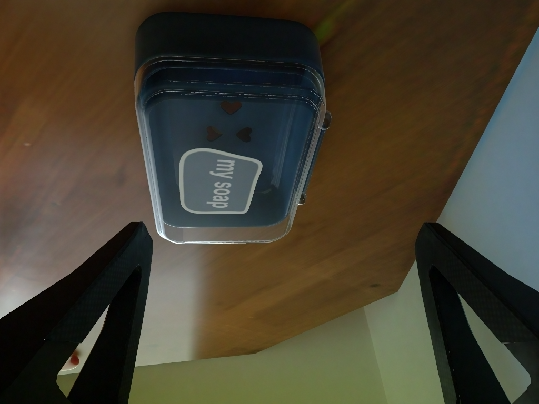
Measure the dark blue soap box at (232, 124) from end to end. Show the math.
True size ≈ 12.4 cm
Opposite edges: (231, 15), (235, 243)
Size in the image = √((235 − 231)² + (243 − 15)²) = 228 px
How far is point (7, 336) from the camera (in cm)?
7.9
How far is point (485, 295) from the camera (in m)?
0.097
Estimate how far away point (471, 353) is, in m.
0.118
